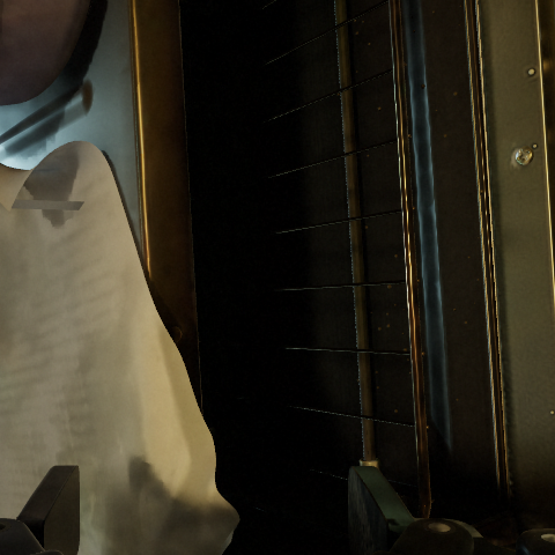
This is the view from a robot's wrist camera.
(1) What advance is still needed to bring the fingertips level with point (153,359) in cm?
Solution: ~2.5 cm
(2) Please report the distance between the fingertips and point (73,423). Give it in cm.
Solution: ~8.4 cm
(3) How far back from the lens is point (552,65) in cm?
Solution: ~29.6 cm
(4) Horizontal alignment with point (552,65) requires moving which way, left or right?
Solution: Right
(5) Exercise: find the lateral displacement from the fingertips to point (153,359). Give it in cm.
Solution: Left 1.8 cm
